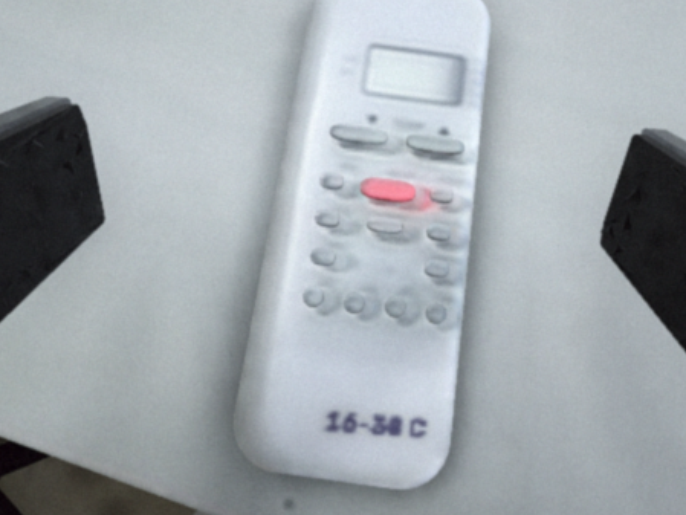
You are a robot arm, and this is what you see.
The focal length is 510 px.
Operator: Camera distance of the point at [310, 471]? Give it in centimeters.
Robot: ~11.8 centimeters
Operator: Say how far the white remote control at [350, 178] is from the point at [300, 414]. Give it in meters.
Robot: ~0.060 meters
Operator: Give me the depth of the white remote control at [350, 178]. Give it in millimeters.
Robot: ~132 millimeters
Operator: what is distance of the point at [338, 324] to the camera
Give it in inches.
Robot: ~4.9 inches
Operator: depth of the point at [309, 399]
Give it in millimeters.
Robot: ~121 millimeters
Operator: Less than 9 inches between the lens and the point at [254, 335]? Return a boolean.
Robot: true
